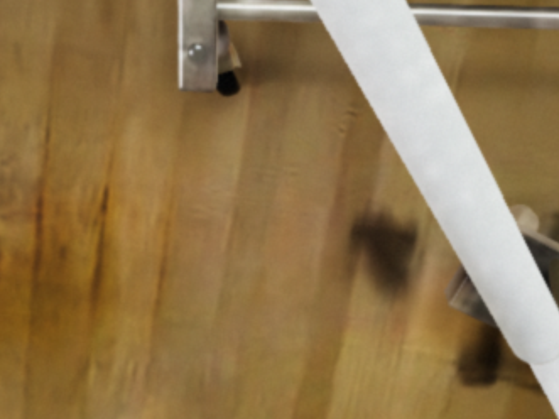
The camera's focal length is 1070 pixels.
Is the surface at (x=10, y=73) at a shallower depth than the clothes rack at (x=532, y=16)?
No.
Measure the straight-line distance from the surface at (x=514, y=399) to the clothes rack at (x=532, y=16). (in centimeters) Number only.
37.7
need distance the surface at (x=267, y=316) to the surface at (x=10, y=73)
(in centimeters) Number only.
29.4
